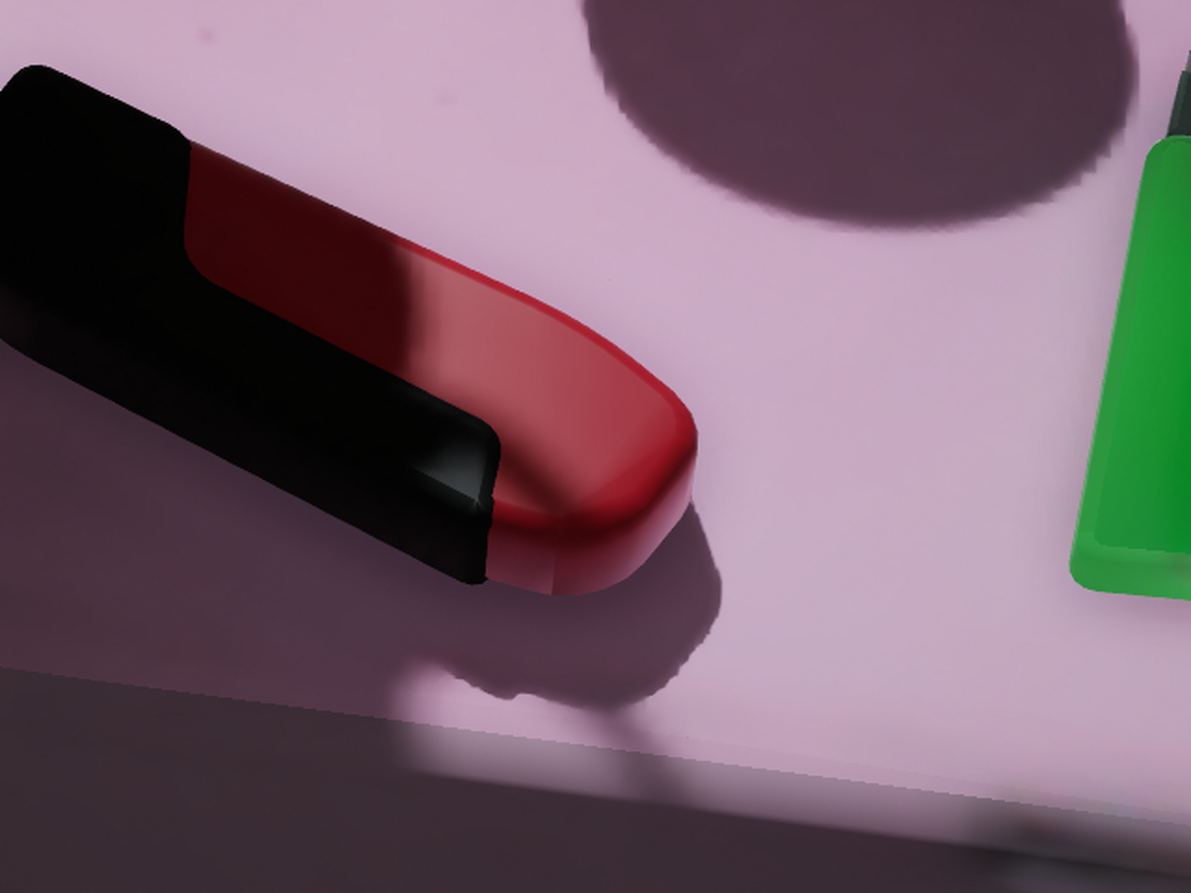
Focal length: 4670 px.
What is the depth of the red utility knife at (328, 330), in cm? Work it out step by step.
Physical size: about 3.4 cm
Edges: (255, 476), (380, 227)
Size in the image = sqrt((380 - 255)^2 + (476 - 227)^2) = 279 px
Depth = focal length * physical size / size in the image = 4670 * 3.4 / 279 = 56.9 cm
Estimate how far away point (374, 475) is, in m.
0.544
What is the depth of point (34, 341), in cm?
56.2
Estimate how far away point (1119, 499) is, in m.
0.555
